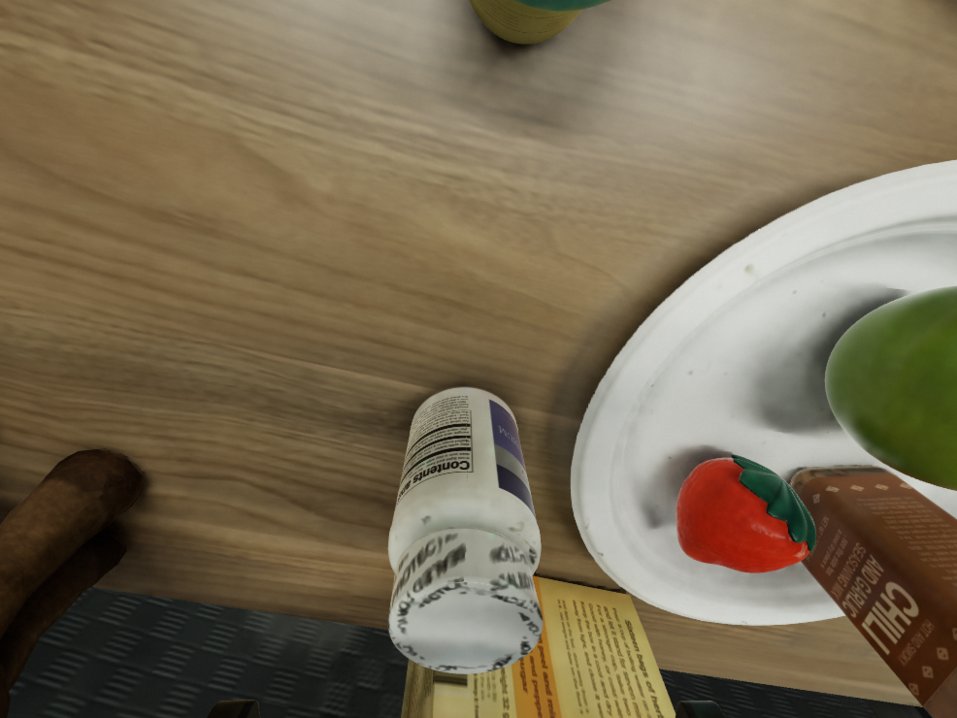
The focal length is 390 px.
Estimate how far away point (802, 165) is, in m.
0.129
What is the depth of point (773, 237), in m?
0.117
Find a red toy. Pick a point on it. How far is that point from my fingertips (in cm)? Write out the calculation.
Where the fingertips would meet: at (467, 669), depth ~ 8.5 cm
Red toy: at (717, 500), depth ~ 15.0 cm
Forward = object depth - fingertip depth = 15.0 - 8.5 = 6.5 cm
Right of the fingertips ~ 9.7 cm
Down from the fingertips ~ -1.2 cm
Distance = sqrt(forward**2 + right**2 + down**2) = sqrt(6.5**2 + 9.7**2 + (-1.2)**2) = 11.7 cm
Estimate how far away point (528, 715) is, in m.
0.153
